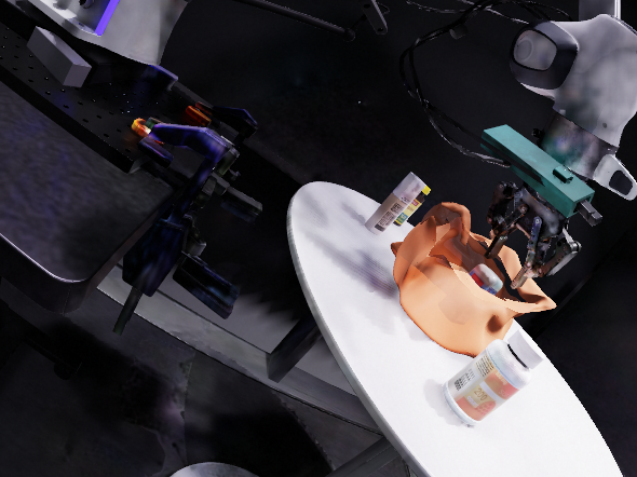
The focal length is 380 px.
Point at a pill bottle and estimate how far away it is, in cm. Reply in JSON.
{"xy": [489, 376], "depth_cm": 32.5}
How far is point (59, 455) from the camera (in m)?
0.76
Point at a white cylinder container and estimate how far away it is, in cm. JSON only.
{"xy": [378, 220], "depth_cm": 62.6}
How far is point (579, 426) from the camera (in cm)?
66.1
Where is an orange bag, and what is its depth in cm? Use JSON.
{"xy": [425, 253], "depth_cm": 48.4}
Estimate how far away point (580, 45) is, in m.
0.32
